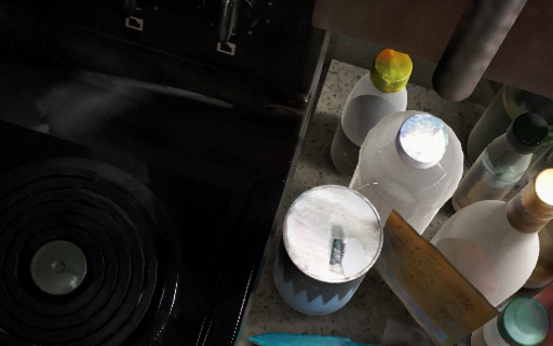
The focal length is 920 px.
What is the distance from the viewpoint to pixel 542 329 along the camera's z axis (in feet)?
2.510

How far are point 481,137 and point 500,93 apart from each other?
0.069 meters

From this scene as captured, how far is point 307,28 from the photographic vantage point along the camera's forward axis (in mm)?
684

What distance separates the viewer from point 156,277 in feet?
2.698

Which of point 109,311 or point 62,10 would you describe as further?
point 109,311

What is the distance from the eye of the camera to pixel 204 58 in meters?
0.736

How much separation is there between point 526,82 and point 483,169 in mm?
512

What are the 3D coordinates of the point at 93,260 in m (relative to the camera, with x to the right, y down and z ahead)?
(-0.163, 0.078, 0.821)

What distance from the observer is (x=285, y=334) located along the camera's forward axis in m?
0.856

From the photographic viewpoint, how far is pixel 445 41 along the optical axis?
30.0 centimetres

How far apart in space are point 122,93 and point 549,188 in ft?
1.366

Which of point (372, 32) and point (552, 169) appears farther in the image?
point (552, 169)

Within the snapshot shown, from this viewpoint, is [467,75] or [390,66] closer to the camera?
[467,75]

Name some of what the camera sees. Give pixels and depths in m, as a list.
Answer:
- blue canister (324, 243): 0.752 m
- yellow-brown packet (437, 295): 0.783 m

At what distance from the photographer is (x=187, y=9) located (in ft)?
2.297

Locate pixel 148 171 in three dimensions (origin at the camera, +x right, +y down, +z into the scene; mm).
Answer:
(-120, -2, 865)

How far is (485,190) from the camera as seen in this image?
0.832 metres

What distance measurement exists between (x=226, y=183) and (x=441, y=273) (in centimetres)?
22.6
